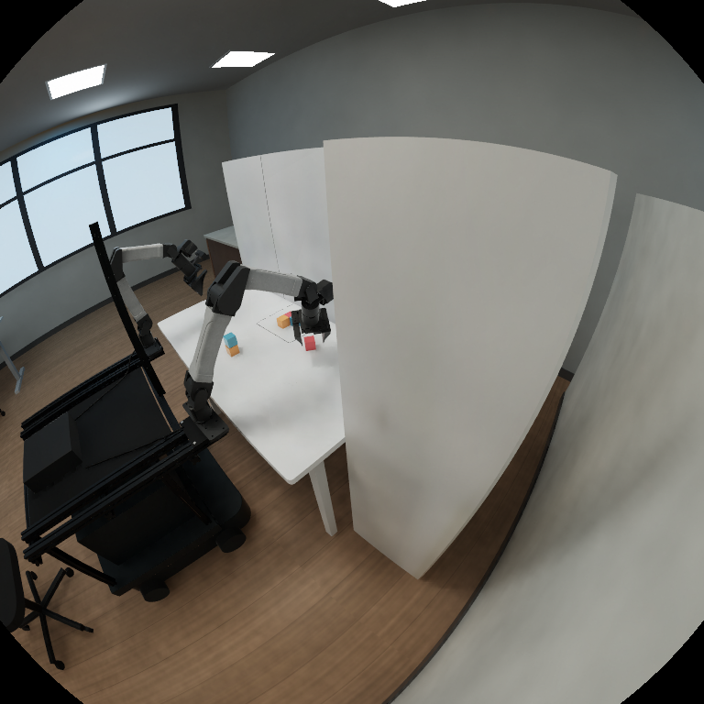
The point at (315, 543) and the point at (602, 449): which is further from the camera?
The point at (315, 543)
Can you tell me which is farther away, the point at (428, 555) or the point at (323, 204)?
The point at (323, 204)
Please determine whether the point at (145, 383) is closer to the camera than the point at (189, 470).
Yes
